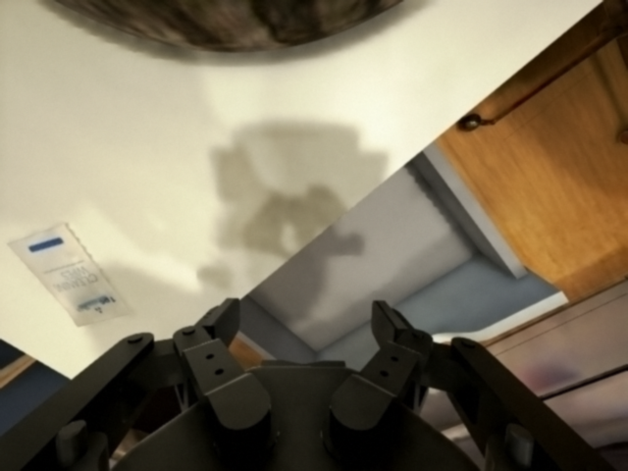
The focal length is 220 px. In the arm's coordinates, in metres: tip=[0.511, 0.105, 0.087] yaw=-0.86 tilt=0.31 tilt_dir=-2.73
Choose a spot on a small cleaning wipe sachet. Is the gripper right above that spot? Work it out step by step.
Small cleaning wipe sachet: at (44, 255)
Where the gripper would land: (319, 227)
Gap right in the picture ≈ -0.193 m
Gap up in the picture ≈ 0.022 m (measured parallel to the ground, though from here the point appears below the landing spot)
Picture right, in the arm's axes = (cos(yaw), sin(yaw)) = (cos(-0.86), sin(-0.86)) = (0.652, -0.758)
Picture up, in the arm's axes = (-sin(yaw), cos(yaw)) = (0.758, 0.652)
Move = gap right × picture right + gap up × picture up = -0.193 × (0.652, -0.758) + 0.022 × (0.758, 0.652) = (-0.109, 0.161) m
Target = tip + move = (0.511, 0.105) + (-0.109, 0.161) = (0.402, 0.266) m
Length of the move = √((-0.109)² + 0.161²) = 0.194 m
Lined up (within 0.02 m)? 0.194 ≥ 0.02, so no
